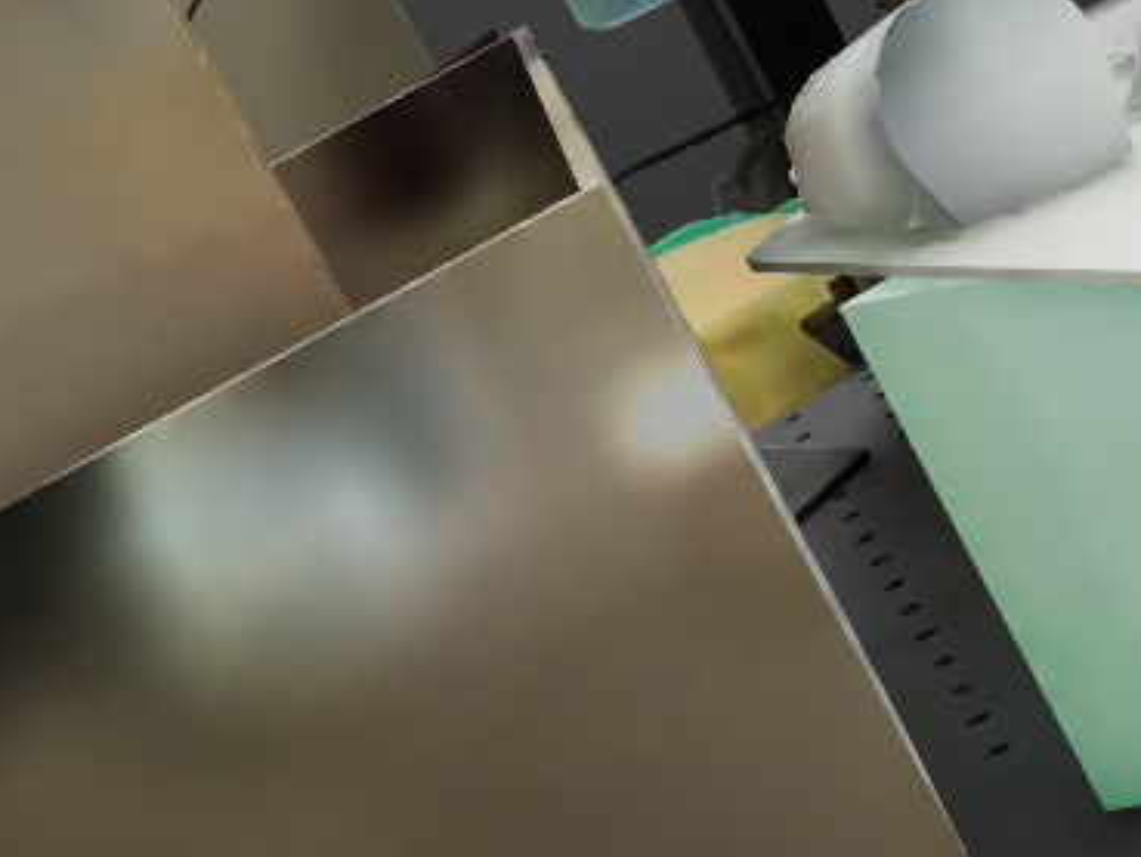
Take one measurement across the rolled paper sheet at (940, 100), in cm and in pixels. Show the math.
Actual size ≈ 4.5 cm
Opposite edges: (899, 7), (992, 216)
Apparent size = √((992 − 899)² + (216 − 7)²) = 229 px
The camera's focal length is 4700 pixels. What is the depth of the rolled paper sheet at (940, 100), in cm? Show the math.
Distance = focal length × actual size / apparent size = 4700 × 4.5 / 229 = 92.4 cm
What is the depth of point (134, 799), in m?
0.91
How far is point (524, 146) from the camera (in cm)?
111.8
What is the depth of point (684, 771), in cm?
92.1
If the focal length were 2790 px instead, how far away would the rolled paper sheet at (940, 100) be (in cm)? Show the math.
Distance = focal length × actual size / apparent size = 2790 × 4.5 / 229 = 54.8 cm
